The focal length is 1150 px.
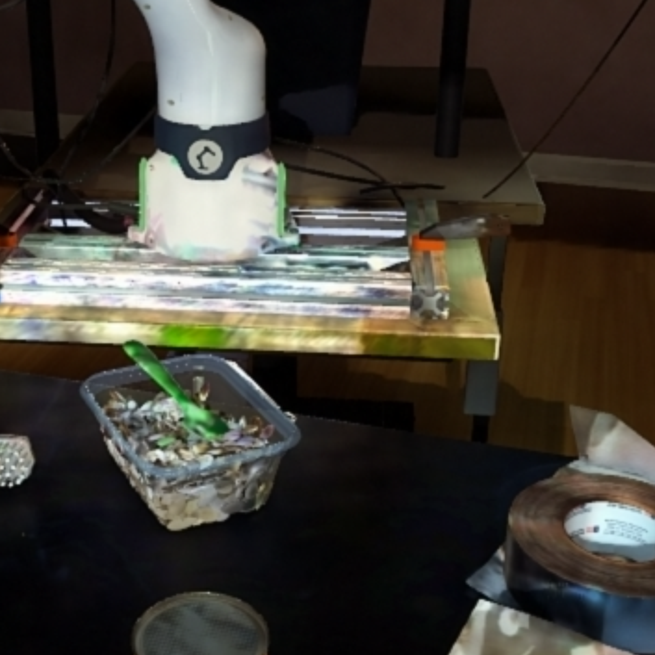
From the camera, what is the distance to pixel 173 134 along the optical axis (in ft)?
3.75

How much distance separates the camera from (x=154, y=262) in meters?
1.25

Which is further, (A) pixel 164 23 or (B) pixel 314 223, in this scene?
(B) pixel 314 223

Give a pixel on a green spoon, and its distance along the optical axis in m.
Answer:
(193, 416), 0.983 m

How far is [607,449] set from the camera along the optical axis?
3.391ft

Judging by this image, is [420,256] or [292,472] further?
[420,256]

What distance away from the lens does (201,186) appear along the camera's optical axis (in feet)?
3.79

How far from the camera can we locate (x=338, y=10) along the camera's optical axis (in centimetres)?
160.5

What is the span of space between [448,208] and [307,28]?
373mm

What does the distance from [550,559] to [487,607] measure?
57mm

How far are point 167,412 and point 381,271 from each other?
299mm

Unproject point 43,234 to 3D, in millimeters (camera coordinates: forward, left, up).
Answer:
(1272, 320, 105)

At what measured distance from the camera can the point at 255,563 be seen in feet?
2.90

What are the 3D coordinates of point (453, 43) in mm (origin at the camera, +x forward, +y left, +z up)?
(1542, -167, 379)

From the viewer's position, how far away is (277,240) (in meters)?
1.22

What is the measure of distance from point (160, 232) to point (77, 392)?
194 mm

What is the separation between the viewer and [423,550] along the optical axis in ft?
2.99

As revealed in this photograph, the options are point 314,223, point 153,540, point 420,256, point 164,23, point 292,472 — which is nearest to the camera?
point 153,540
